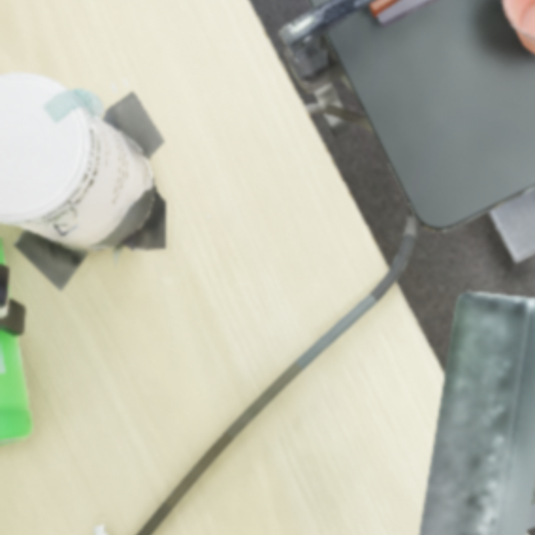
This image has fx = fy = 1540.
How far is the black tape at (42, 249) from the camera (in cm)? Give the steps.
Real span ≈ 4.9 cm
Edges: (20, 234), (74, 272)
Span in pixels = sqrt((74 - 20)^2 + (272 - 234)^2) = 66 px
Distance = focal length * real span / span in pixels = 1540 * 4.9 / 66 = 114.3 cm
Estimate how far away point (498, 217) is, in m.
1.76
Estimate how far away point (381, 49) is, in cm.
112.7
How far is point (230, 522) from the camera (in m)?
1.07
